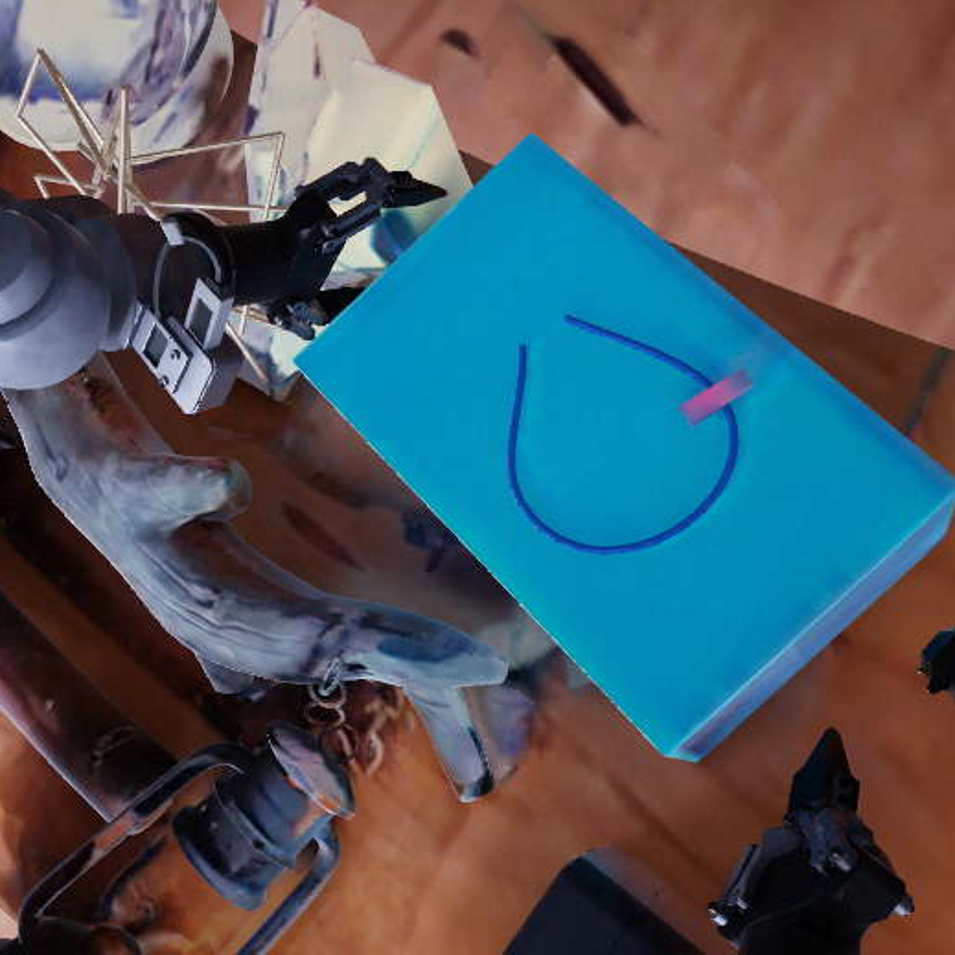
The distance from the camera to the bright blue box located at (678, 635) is 73.3 centimetres.
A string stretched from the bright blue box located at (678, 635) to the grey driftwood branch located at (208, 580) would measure 33.9 centimetres.
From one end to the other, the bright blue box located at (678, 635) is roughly 34.8 centimetres.
